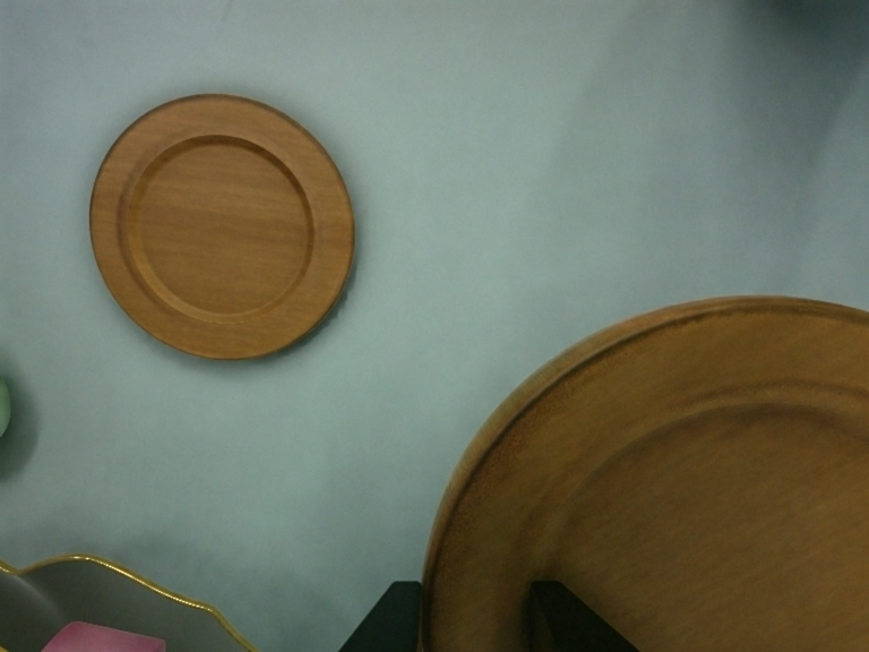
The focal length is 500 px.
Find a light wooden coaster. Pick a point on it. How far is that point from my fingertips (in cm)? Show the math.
Where the fingertips would meet: at (465, 614), depth ≈ 7.2 cm
Light wooden coaster: at (182, 185), depth ≈ 17.2 cm
Forward = object depth − fingertip depth = 17.2 − 7.2 = 10.0 cm
Right of the fingertips ≈ -9.1 cm
Down from the fingertips ≈ -9.0 cm
Distance = √(forward² + right² + down²) = √(10.0² + (-9.1)² + (-9.0)²) = 16.2 cm
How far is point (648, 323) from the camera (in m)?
0.065
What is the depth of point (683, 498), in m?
0.070
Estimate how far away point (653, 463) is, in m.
0.069
